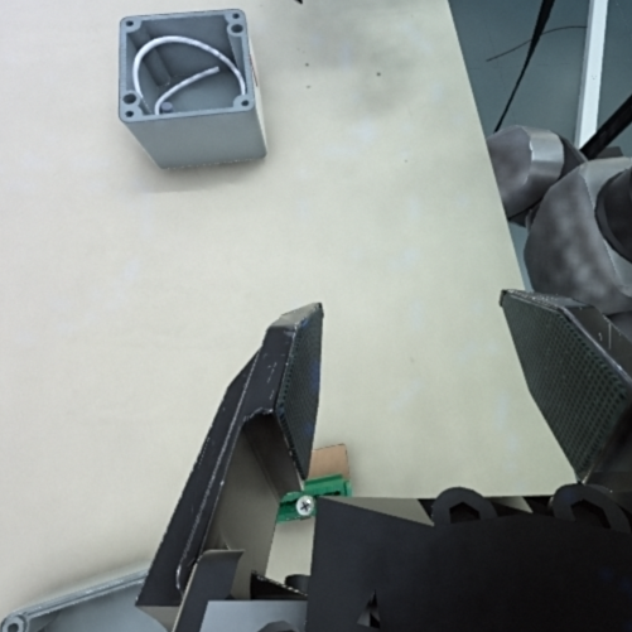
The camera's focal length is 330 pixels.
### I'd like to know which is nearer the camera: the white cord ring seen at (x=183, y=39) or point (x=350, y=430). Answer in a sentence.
Pretty sure it's point (x=350, y=430).

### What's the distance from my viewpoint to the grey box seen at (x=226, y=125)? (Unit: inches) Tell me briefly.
Close to 7.9 inches.

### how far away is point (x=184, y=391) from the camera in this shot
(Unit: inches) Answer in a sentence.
It's about 7.6 inches away.

